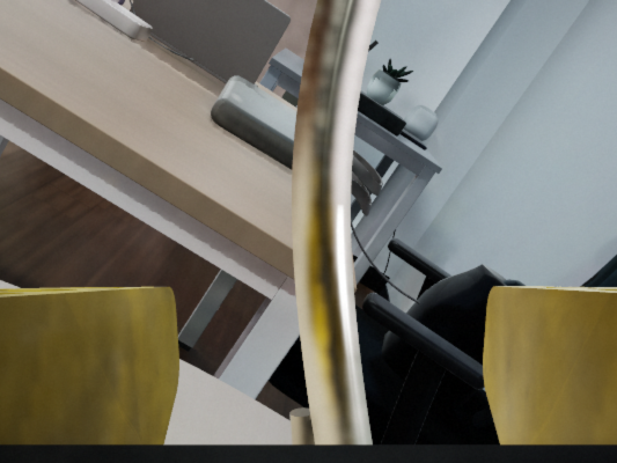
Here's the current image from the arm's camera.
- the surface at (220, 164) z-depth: 95.9cm
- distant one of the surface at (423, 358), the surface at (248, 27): the surface at (248, 27)
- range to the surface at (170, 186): 80.3cm
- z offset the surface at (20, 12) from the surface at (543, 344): 97.5cm
